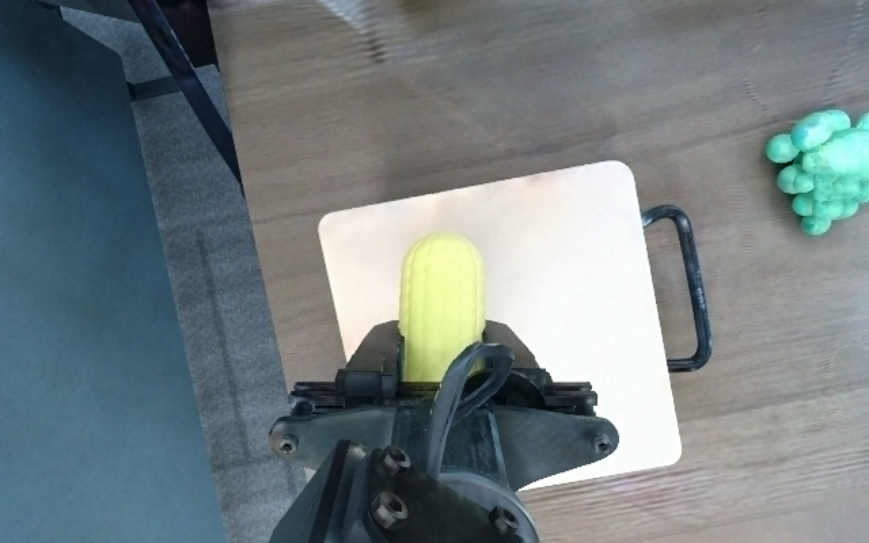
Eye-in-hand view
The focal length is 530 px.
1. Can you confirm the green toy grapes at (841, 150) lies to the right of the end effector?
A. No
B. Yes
B. Yes
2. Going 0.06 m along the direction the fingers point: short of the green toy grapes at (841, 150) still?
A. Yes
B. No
A. Yes
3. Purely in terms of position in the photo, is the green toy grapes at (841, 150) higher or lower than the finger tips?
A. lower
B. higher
B. higher
